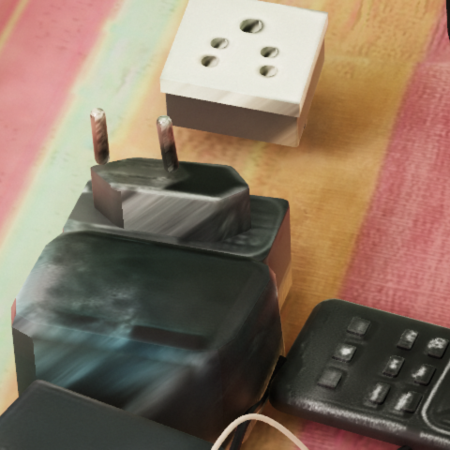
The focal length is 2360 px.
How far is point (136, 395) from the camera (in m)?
0.67
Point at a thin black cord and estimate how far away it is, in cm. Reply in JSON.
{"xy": [258, 405], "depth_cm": 68.1}
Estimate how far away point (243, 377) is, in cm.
66.6
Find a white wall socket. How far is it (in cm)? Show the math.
Position in the image: (269, 51)
Opposite edges: (168, 54), (318, 81)
Apparent span = √((318 − 168)² + (81 − 54)²) = 152 px
Real span ≈ 5.1 cm
Distance = focal length × real span ÷ apparent span = 2360 × 5.1 ÷ 152 = 79.2 cm
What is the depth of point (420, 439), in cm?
66.9
